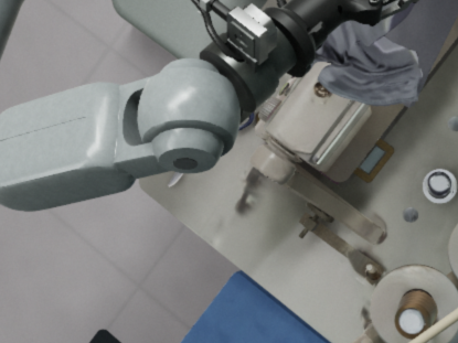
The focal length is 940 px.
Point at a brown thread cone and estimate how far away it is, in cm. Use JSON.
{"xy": [411, 324], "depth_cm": 122.0}
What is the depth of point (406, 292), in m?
1.333
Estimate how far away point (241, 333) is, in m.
1.641
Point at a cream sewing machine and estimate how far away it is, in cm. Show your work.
Position in the image: (275, 168)
Edge pixels: (257, 147), (293, 174)
Span in the image = sqrt((293 - 257)**2 + (174 - 147)**2) = 45 px
True span ~ 6.6 cm
Depth = focal length * true span / span in the image = 940 * 6.6 / 45 = 137.9 cm
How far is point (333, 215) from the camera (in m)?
1.512
